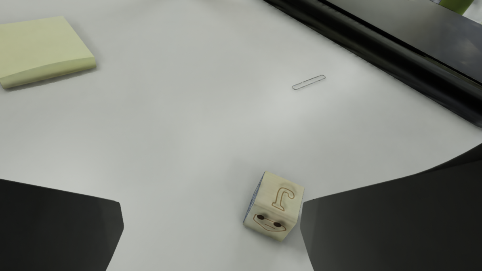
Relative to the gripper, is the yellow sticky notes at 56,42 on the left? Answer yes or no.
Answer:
Yes.
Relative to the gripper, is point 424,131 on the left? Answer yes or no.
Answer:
No.
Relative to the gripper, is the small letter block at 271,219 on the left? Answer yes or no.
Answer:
No.
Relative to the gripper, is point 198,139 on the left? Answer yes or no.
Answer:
Yes.
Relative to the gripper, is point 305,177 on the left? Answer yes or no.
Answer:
No.
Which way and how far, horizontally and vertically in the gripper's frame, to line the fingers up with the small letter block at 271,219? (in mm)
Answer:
34 mm right; 63 mm down.
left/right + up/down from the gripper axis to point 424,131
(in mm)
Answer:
221 mm right; 71 mm down.
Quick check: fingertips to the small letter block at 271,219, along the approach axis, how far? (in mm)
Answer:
68 mm.
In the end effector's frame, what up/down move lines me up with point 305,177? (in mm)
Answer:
71 mm down.
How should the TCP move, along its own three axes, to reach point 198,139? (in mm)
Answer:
18 mm left; 45 mm down; 145 mm forward.
